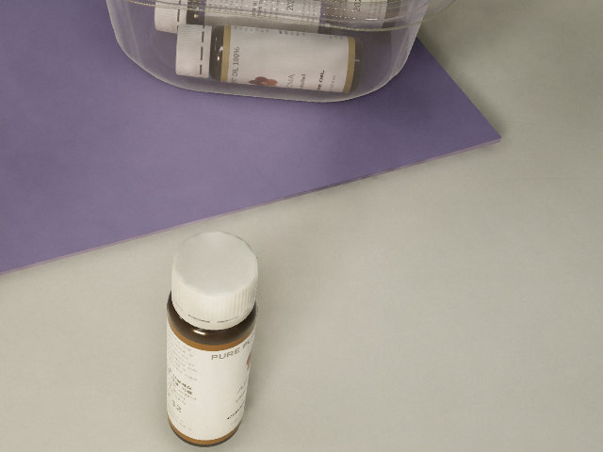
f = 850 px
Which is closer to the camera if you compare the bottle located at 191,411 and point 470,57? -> Closer: the bottle located at 191,411
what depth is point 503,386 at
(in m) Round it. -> Maybe 0.29 m.
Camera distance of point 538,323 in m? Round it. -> About 0.31 m.
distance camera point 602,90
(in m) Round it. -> Depth: 0.40 m.
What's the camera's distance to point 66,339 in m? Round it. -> Maybe 0.28 m.
